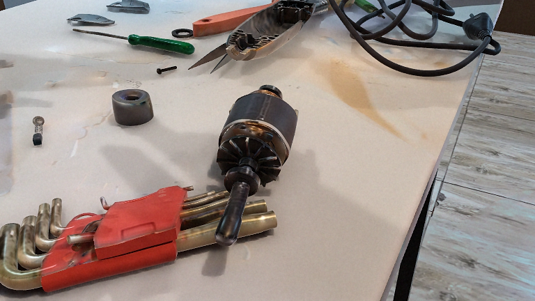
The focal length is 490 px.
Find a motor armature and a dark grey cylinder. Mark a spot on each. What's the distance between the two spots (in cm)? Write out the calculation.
Motor armature: at (251, 152), depth ≈ 26.1 cm
Dark grey cylinder: at (138, 105), depth ≈ 32.9 cm
Difference across the image ≈ 8.4 cm
Depth difference = 32.9 - 26.1 = 6.8 cm
Straight-line distance = √(difference across the image² + depth difference²) = √(8.4² + 6.8²) = 10.8 cm
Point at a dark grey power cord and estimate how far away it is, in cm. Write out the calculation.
Pixel: (474, 24)
Edges: (351, 38), (491, 38)
Apparent size = 491 - 351 = 140 px
True size ≈ 12.7 cm
Depth = focal length × true size / apparent size = 490 × 12.7 / 140 = 44.5 cm
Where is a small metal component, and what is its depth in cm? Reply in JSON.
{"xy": [39, 122], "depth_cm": 33.4}
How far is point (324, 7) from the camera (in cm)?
55.2
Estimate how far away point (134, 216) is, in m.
0.227
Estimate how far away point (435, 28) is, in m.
0.445
